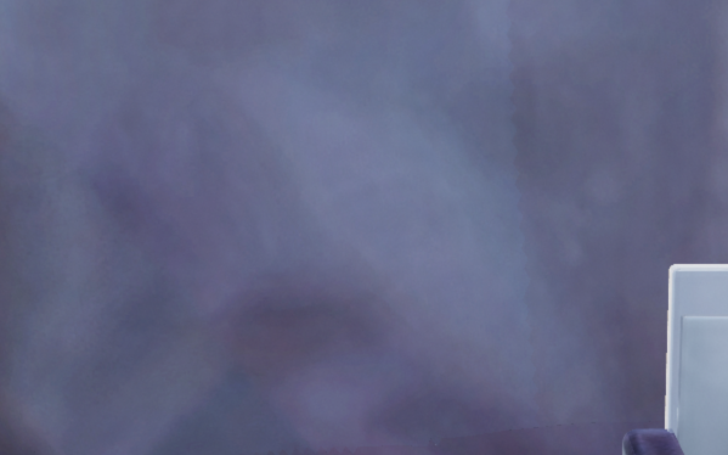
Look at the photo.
Please tell me the depth of the point at <577, 63> as seen from the camera.

22.1 centimeters

Could you tell me how far apart the point at <653, 280> and the point at <27, 276> really are?

12.1 centimeters

Is the point at <15, 398> less than 20 centimeters from the camera? Reply YES or NO.

NO

